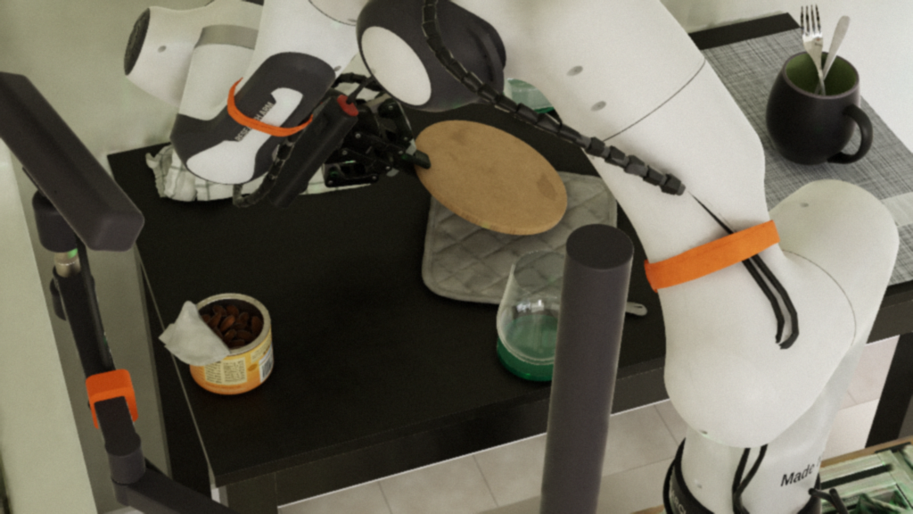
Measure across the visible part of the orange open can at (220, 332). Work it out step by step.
Actual span ~ 10.3 cm
Endpoints: (195, 304), (263, 381)
Span in pixels = sqrt((263 - 195)**2 + (381 - 304)**2) = 103 px
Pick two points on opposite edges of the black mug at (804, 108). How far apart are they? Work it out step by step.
Actual span ~ 10.8 cm
Endpoints: (766, 110), (860, 106)
Span in pixels = sqrt((860 - 766)**2 + (110 - 106)**2) = 94 px
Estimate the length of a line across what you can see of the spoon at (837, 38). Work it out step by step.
Actual span ~ 7.5 cm
Endpoints: (822, 77), (847, 16)
Span in pixels = sqrt((847 - 822)**2 + (77 - 16)**2) = 66 px
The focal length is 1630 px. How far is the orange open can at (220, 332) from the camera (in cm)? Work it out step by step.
Distance = focal length * actual span / span in pixels = 1630 * 10.3 / 103 = 163.0 cm
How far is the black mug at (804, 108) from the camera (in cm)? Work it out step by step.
Distance = focal length * actual span / span in pixels = 1630 * 10.8 / 94 = 187.3 cm
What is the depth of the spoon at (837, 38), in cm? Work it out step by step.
Distance = focal length * actual span / span in pixels = 1630 * 7.5 / 66 = 185.2 cm
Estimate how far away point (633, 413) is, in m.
2.60
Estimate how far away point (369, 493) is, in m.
2.48
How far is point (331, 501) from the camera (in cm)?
246.1
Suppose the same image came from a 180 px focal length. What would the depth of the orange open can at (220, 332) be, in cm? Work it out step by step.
Distance = focal length * actual span / span in pixels = 180 * 10.3 / 103 = 18.0 cm
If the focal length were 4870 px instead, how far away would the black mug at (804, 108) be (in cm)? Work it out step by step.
Distance = focal length * actual span / span in pixels = 4870 * 10.8 / 94 = 559.5 cm
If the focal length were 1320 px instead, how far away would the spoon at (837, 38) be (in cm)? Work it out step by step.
Distance = focal length * actual span / span in pixels = 1320 * 7.5 / 66 = 150.0 cm
